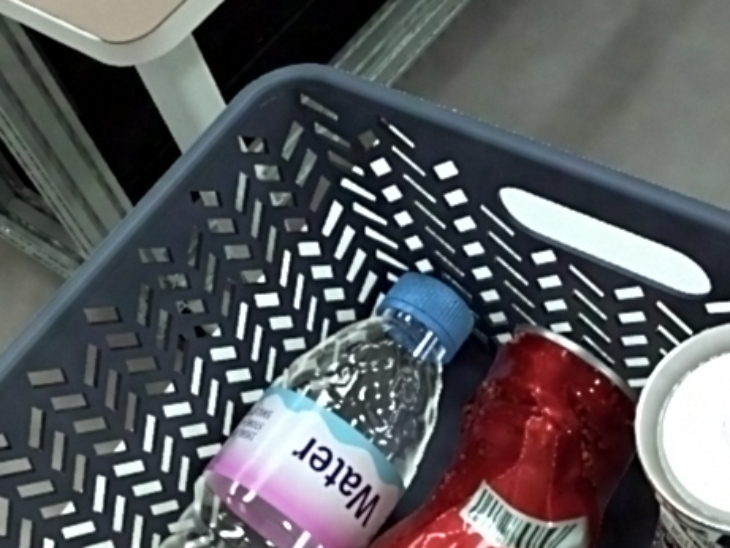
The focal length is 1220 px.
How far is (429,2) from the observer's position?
63.59 inches

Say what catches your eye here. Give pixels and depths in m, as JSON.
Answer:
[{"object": "clear plastic bottle", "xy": [276, 547], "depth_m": 0.356}, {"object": "crushed red can", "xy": [510, 477], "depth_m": 0.353}]

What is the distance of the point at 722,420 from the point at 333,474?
12.5 centimetres

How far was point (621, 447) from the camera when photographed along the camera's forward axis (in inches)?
14.29

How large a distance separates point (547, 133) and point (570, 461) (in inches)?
51.88

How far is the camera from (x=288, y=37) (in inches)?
60.24

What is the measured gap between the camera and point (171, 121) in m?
1.08

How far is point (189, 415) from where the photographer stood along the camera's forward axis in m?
0.38

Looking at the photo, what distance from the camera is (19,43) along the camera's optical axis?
1132 millimetres

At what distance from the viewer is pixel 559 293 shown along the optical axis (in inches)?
14.50

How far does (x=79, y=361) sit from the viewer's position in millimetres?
339

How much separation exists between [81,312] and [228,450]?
0.227ft

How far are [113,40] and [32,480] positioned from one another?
0.31m

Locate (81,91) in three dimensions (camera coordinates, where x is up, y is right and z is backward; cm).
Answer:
(19.9, -30.9, -131.8)

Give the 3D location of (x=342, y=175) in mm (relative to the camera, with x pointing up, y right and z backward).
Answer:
(32, -7, -390)
